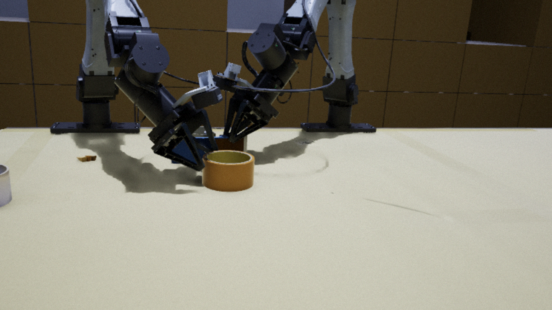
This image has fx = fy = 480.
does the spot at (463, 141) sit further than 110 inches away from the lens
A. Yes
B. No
B.

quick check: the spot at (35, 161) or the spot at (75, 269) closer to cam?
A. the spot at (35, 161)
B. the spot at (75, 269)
B.

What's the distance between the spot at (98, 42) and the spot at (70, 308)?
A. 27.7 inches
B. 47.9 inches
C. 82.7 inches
A.

